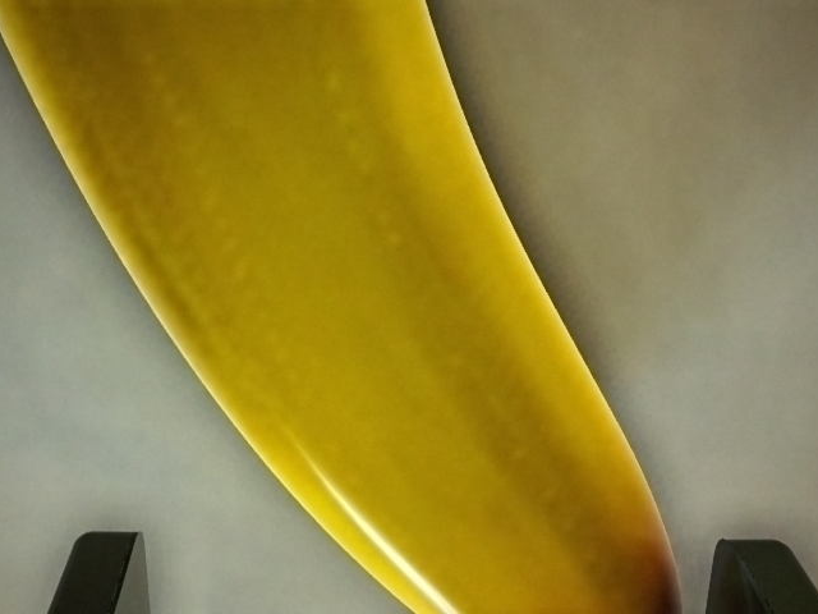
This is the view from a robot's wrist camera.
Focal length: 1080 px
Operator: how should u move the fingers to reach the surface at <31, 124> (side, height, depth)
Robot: 43 millimeters left, 49 millimeters up, 13 millimeters forward.
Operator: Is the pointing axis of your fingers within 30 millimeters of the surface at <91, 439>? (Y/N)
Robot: N.
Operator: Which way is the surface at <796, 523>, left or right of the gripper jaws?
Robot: Right.
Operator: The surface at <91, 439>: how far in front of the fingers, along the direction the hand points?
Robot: About 13 millimeters.
